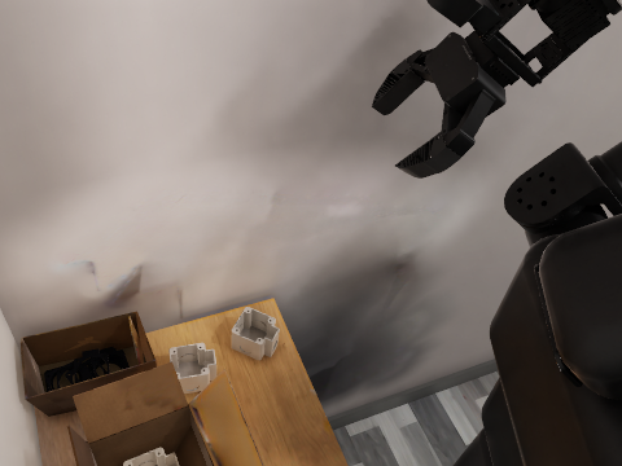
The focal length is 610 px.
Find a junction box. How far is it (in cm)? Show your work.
Location: (261, 341)
Opposite edges: (234, 325), (277, 343)
Size in pixels = sqrt((277 - 234)^2 + (343 - 325)^2) = 47 px
Real size ≈ 7.6 cm
Distance = focal length * real size / size in pixels = 610 * 7.6 / 47 = 98.6 cm
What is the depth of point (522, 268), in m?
0.713
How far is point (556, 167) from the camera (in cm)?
75.2
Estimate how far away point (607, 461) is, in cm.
54.8
